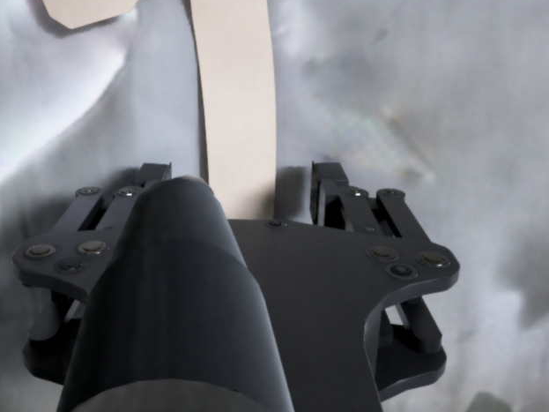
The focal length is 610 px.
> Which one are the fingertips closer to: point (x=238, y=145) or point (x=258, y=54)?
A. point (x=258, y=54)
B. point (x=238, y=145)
B. point (x=238, y=145)
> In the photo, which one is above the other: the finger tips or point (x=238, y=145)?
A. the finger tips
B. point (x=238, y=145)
B. point (x=238, y=145)
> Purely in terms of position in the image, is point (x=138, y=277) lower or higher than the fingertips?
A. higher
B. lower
B. lower
